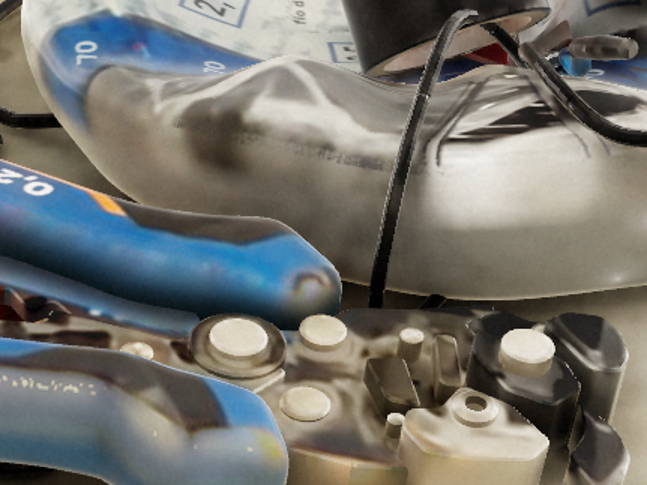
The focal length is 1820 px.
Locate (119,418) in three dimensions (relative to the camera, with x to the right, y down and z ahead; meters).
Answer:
(-0.032, 0.027, 0.281)

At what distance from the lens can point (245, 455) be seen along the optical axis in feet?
0.918

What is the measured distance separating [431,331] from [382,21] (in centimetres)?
7.4

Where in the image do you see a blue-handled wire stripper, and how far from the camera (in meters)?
(401,421), 0.294 meters

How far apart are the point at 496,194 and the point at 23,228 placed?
85 mm

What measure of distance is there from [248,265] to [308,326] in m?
0.015

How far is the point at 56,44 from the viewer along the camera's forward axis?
1.278 ft

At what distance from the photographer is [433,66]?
33.9 centimetres

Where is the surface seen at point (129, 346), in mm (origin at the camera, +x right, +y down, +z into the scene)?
(-32, 17, 301)

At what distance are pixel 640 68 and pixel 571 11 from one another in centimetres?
2.4

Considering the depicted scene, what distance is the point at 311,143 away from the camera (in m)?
0.341

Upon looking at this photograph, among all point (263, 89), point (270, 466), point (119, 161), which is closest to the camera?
point (270, 466)

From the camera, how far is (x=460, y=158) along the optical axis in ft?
1.089

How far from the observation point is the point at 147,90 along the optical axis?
36.6 centimetres

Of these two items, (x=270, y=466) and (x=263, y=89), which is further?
(x=263, y=89)

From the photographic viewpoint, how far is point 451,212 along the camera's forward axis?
335mm

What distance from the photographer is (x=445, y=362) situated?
0.305m
